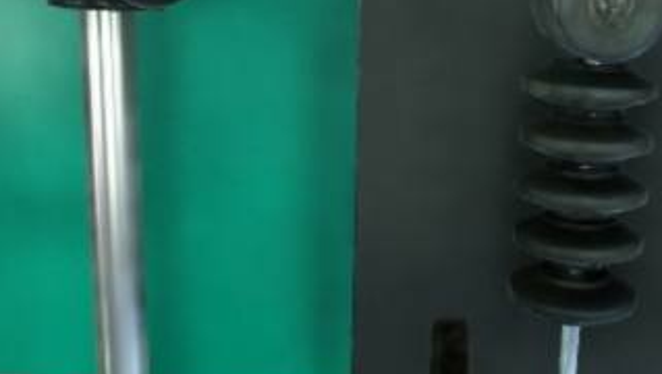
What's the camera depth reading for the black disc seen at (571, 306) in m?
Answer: 0.173 m
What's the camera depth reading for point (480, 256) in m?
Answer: 0.207 m
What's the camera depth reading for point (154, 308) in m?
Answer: 0.352 m
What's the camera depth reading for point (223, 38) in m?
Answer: 0.320 m
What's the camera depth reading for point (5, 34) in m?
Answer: 0.331 m
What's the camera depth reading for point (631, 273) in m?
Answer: 0.203 m
